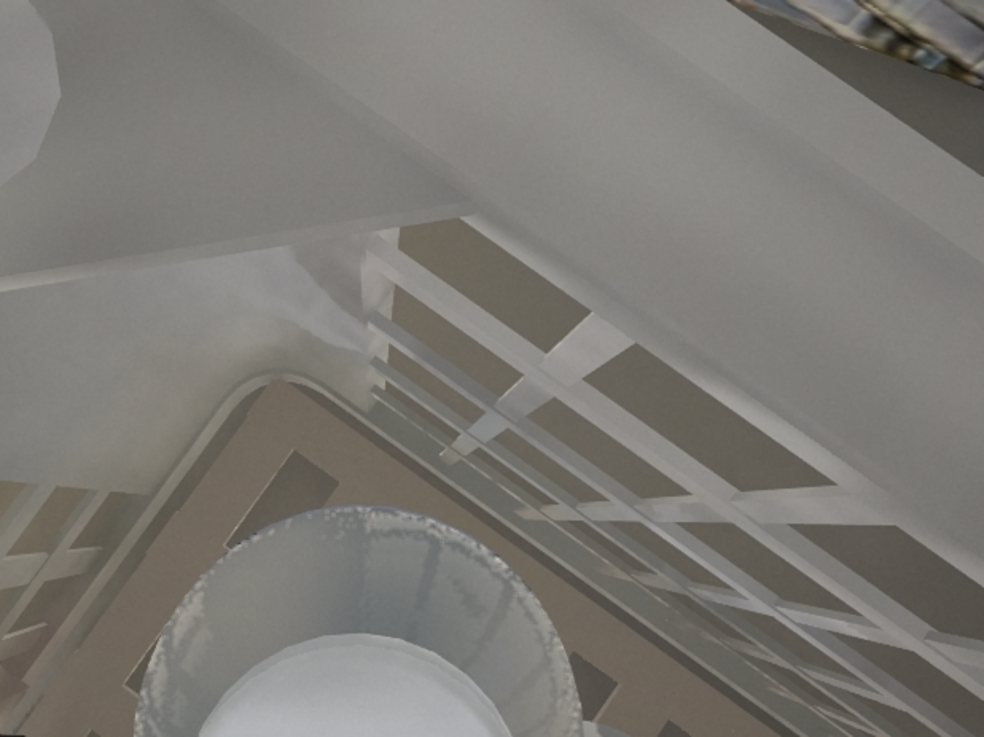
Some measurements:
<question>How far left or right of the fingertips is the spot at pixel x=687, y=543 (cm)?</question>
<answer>3.2 centimetres right.</answer>
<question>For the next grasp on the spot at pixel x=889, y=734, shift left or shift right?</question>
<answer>Right.</answer>
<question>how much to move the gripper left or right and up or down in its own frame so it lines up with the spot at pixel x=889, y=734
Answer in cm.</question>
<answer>6.7 centimetres right / 5.0 centimetres down.</answer>
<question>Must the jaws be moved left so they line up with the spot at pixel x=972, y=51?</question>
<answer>No.</answer>
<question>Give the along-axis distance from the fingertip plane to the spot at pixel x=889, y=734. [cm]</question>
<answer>6.3 centimetres.</answer>
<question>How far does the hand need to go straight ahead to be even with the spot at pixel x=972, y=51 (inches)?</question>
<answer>8.0 inches.</answer>
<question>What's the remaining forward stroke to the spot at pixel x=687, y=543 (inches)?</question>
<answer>1.7 inches.</answer>
